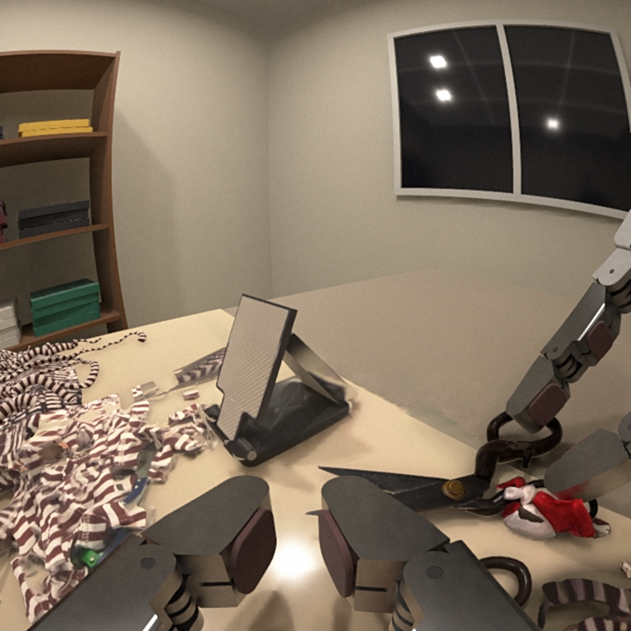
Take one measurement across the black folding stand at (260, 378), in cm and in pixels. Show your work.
Actual size ≈ 10.3 cm
Edges: (229, 335), (305, 440)
Size in the image = √((305 - 229)² + (440 - 335)²) = 130 px
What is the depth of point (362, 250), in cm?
197.7
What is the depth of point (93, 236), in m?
1.334
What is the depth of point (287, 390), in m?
0.289
